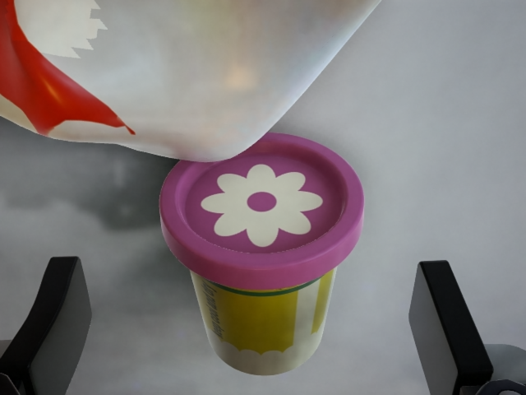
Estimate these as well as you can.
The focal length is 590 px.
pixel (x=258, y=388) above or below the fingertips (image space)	below
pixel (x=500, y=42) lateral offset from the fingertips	right by 67 mm
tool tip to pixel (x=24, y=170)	74 mm
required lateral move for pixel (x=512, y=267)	right
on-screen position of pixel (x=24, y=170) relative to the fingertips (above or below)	above
